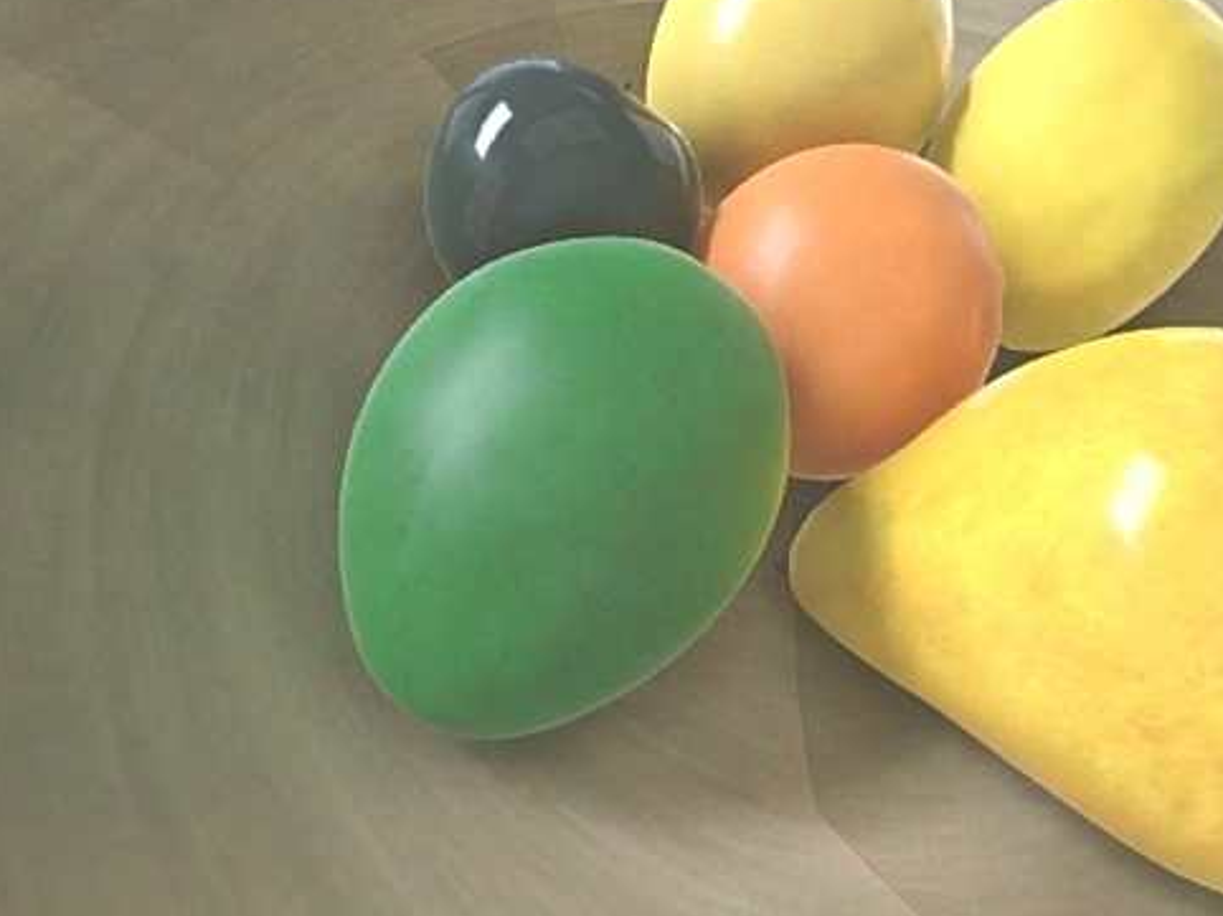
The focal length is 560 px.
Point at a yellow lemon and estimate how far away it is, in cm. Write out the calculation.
Position in the image: (1117, 206)
Edges: (1050, 5), (1159, 296)
Span in pixels = sqrt((1159 - 1050)^2 + (296 - 5)^2) = 311 px
Physical span: about 6.9 cm
Distance = focal length * physical span / span in pixels = 560 * 6.9 / 311 = 12.4 cm
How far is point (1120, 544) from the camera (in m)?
0.065
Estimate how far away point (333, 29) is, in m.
0.132
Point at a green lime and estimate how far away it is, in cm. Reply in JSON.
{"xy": [478, 468], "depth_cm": 6.2}
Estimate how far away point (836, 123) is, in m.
0.127
